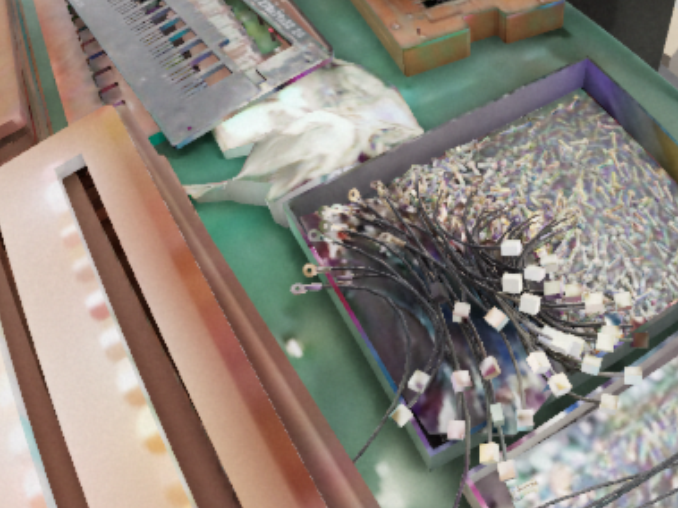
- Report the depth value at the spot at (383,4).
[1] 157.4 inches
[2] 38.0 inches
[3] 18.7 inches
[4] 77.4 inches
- 3
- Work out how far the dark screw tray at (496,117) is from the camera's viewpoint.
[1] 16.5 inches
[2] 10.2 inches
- 1
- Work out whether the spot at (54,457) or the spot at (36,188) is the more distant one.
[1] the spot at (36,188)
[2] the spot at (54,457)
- 1
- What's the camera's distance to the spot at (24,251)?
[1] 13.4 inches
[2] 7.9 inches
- 1
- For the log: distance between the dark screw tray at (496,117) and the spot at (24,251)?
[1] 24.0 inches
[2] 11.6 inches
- 2
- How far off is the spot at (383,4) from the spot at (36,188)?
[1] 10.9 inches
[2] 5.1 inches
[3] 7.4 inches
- 1
